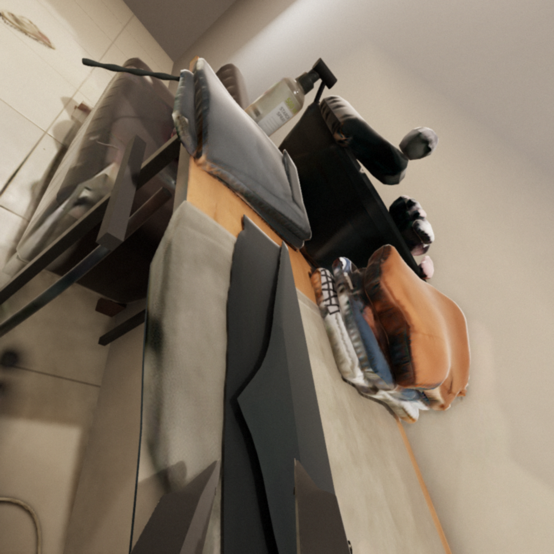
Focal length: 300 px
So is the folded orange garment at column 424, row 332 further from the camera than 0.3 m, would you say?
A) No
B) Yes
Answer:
B
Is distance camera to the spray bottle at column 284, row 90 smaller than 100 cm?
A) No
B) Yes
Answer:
B
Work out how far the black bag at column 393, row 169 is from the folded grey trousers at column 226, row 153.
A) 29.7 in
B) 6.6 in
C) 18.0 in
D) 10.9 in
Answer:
D
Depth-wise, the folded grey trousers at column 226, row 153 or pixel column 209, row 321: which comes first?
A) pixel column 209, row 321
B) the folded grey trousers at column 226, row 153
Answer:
A
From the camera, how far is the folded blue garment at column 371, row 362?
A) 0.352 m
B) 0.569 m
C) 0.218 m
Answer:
A
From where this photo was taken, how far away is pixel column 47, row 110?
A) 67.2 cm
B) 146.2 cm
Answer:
B
